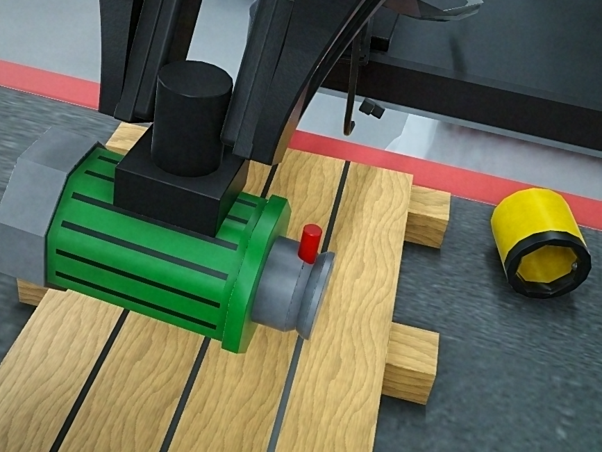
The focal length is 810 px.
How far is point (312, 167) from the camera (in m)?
0.460
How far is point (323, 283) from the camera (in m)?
0.253
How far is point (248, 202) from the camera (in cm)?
26.2
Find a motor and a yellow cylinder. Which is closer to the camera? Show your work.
Motor: at (90, 240), depth ≈ 25.5 cm
Yellow cylinder: at (532, 227), depth ≈ 41.7 cm
Compare the depths: 25.5 < 41.7
Closer: motor
